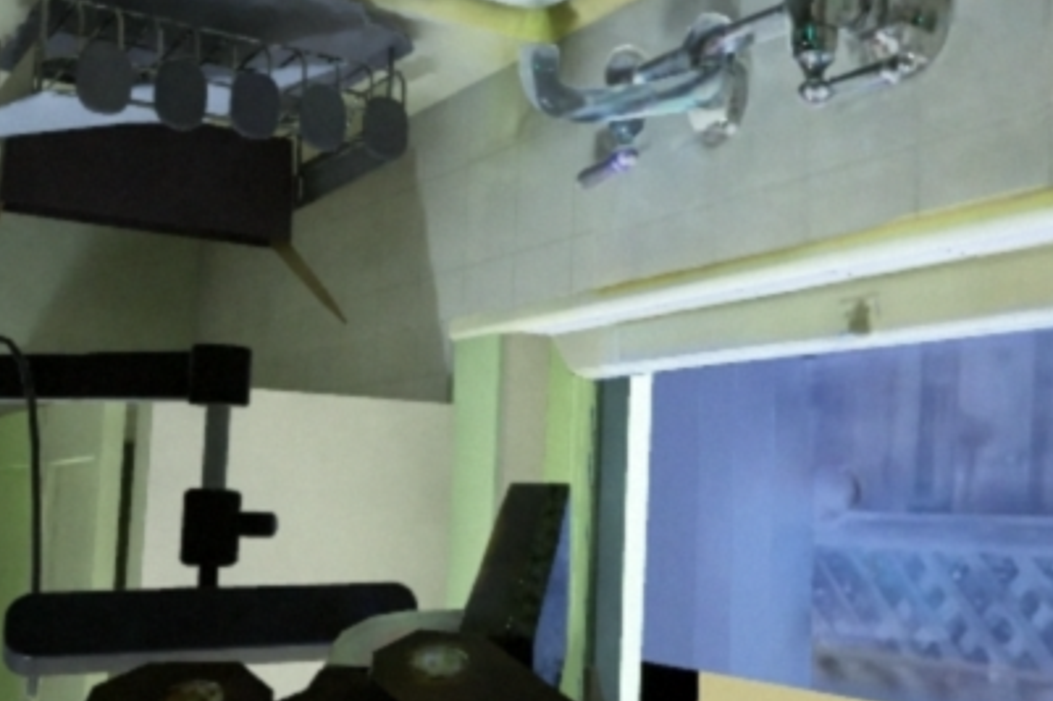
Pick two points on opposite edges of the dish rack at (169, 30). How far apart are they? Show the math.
Actual span: about 38.2 cm
Edge pixels: (28, 10), (409, 129)
Span in the image = sqrt((409 - 28)^2 + (129 - 10)^2) = 399 px
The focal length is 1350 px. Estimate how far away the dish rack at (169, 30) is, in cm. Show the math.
Distance = focal length * actual span / span in the image = 1350 * 38.2 / 399 = 129.2 cm
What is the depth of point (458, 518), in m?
1.405
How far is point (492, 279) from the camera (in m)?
1.378
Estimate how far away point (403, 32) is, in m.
1.256
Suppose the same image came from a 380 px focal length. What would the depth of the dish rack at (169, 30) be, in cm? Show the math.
Distance = focal length * actual span / span in the image = 380 * 38.2 / 399 = 36.4 cm
